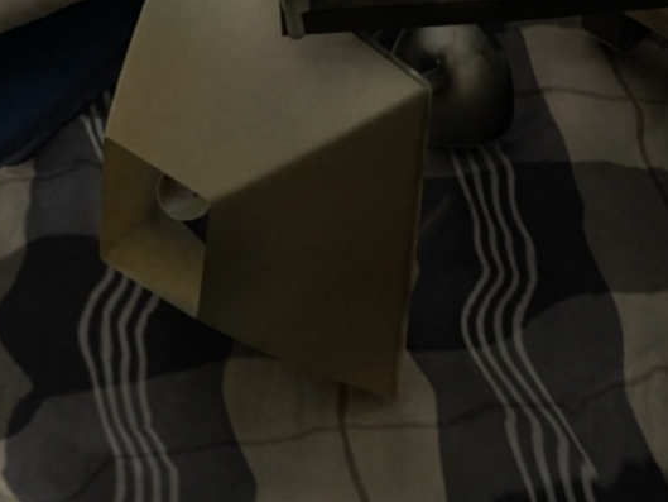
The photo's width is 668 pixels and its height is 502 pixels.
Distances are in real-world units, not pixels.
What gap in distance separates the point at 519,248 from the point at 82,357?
1.223ft

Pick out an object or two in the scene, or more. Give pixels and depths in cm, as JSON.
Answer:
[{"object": "bedside lamp", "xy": [198, 96], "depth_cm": 284.2}]

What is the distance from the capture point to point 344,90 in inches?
110.63

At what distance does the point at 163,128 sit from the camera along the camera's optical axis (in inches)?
111.80

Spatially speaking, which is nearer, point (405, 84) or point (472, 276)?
point (405, 84)

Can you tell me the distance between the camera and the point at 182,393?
298.3 centimetres

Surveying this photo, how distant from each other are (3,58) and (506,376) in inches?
21.14

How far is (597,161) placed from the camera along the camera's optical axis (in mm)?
3161

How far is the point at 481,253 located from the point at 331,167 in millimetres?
317

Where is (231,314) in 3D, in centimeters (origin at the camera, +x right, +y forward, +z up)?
(-7.8, 286.6, -4.8)

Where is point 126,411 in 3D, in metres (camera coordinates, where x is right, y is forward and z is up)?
(-0.164, 2.976, -0.127)

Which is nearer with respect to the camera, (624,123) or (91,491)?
(91,491)

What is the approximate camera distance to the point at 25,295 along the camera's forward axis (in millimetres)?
3068

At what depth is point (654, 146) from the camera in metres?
3.193

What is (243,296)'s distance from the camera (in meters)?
2.859

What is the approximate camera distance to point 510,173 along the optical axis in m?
3.146

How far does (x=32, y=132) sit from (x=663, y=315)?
0.552m

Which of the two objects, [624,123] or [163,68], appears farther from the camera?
[624,123]
